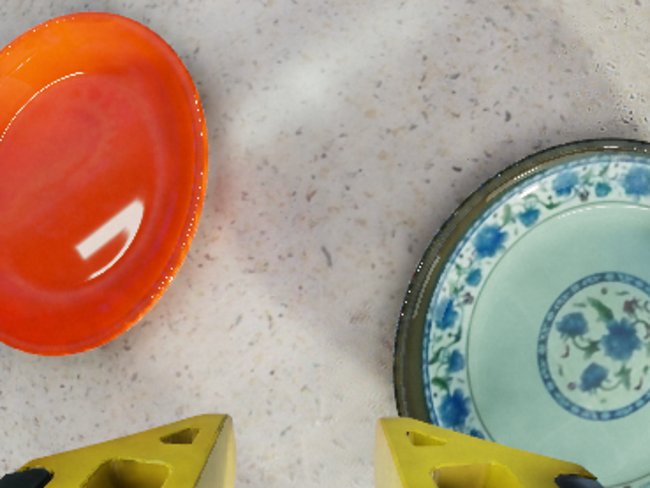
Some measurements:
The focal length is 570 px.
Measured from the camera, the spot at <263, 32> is 23 cm away.
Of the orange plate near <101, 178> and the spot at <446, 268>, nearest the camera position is the spot at <446, 268>.
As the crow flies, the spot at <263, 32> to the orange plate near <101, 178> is 9 cm.
